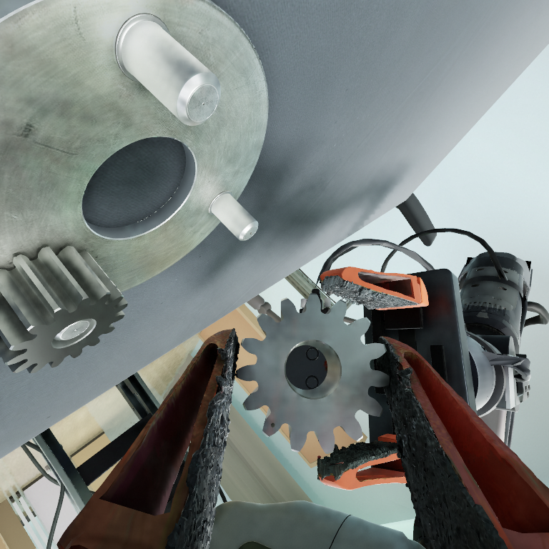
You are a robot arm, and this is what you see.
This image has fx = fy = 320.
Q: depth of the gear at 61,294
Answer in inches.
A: Depth: 4.3 inches.
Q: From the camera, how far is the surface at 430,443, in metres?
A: I'd say 0.061 metres.
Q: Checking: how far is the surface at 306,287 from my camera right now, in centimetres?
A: The camera is 133.4 centimetres from the surface at 306,287.
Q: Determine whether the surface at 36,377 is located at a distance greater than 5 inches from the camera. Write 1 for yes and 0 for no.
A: 1
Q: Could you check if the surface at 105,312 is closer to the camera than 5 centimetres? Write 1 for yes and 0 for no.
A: 0
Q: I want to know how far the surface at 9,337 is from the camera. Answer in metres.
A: Depth: 0.098 metres.
